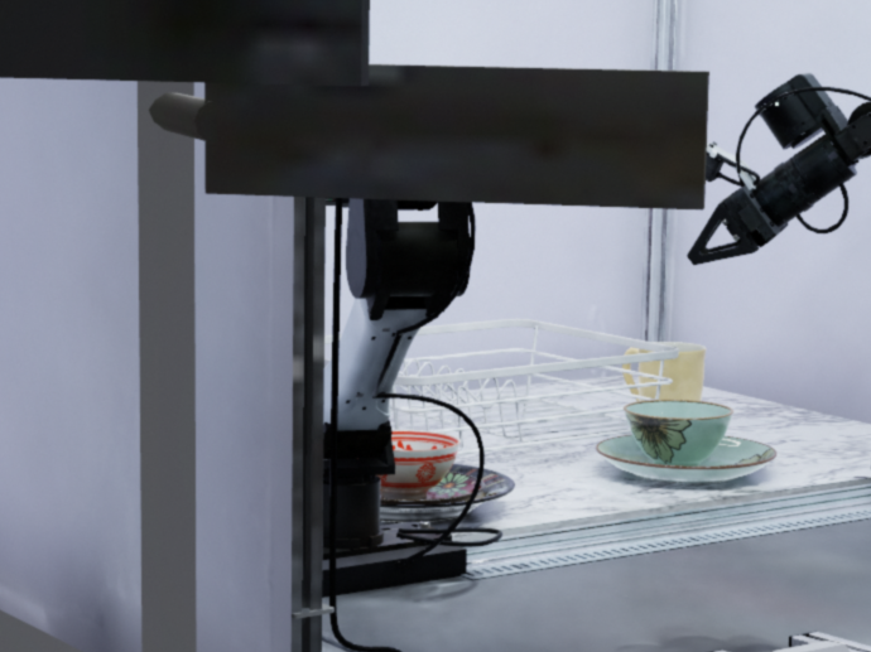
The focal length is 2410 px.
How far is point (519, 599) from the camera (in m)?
2.139
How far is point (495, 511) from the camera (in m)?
2.474
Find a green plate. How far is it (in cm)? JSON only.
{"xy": [740, 459], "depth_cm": 270.7}
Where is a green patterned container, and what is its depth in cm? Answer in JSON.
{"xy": [663, 440], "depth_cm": 263.2}
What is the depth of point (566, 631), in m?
2.037
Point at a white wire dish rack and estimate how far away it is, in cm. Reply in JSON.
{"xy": [660, 352], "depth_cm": 277.0}
